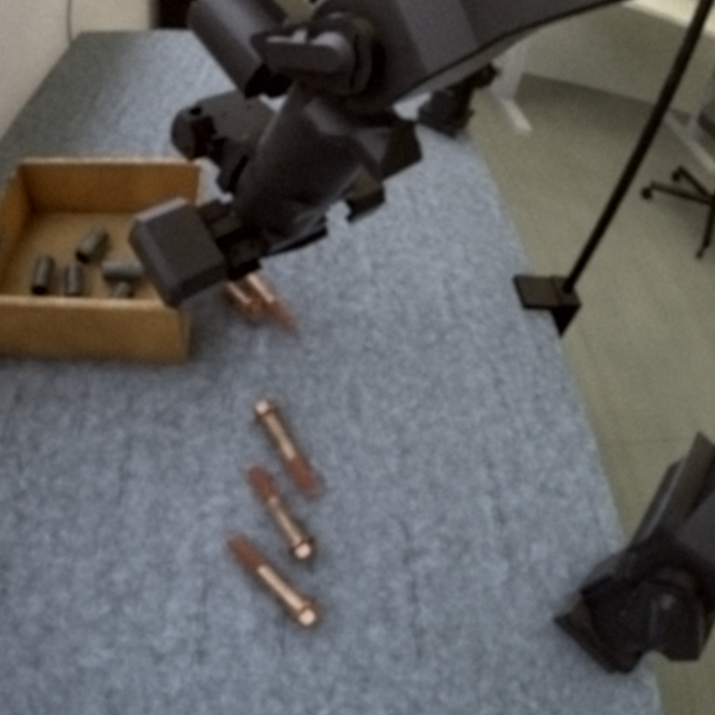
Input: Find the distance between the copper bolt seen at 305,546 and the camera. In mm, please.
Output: 346
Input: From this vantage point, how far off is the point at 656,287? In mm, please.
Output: 1846
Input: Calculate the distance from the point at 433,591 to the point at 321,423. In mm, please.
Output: 146
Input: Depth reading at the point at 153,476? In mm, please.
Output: 372
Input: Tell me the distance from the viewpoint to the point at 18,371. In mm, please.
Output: 395
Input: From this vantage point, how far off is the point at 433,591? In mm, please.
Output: 360
